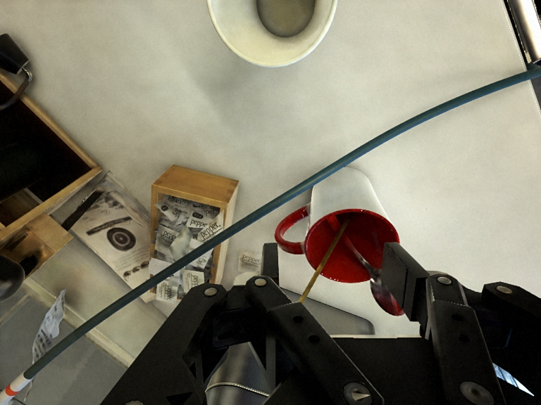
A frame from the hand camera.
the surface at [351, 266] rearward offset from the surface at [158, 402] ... 10.5 in
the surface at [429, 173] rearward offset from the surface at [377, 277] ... 2.4 in
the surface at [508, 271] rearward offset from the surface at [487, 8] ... 5.4 in
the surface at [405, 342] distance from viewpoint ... 3.7 in
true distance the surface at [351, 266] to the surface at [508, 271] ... 10.0 in
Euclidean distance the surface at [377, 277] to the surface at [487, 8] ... 10.7 in
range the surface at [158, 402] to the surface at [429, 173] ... 14.9 in
